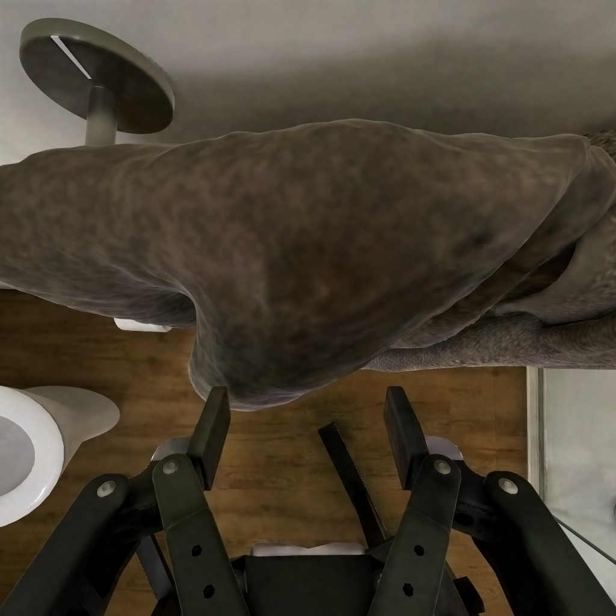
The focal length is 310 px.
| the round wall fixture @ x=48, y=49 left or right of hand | left |
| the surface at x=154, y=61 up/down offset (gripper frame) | up by 5in |
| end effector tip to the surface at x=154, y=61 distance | 6in |
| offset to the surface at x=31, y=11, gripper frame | left by 4in, up by 6in, forward by 1in |
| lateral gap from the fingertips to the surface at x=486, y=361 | right by 5in |
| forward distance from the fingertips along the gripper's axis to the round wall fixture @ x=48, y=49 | 1in |
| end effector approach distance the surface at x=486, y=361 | 2in |
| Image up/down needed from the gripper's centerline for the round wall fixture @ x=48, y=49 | up |
